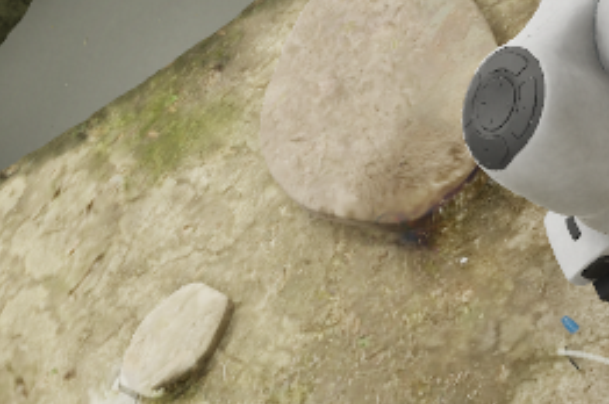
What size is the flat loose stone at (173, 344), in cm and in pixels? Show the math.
Real size ≈ 16.0 cm
Endpoints: (140, 394), (211, 288)
Size in the image = sqrt((211 - 140)^2 + (394 - 288)^2) = 128 px
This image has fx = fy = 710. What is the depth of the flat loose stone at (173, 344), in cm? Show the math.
Depth = focal length * real size / size in the image = 710 * 16.0 / 128 = 88.8 cm
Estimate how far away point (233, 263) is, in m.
0.96
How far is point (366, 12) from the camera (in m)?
1.01
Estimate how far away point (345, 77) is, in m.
0.97
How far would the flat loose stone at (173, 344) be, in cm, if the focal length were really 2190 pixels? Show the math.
Depth = focal length * real size / size in the image = 2190 * 16.0 / 128 = 273.8 cm
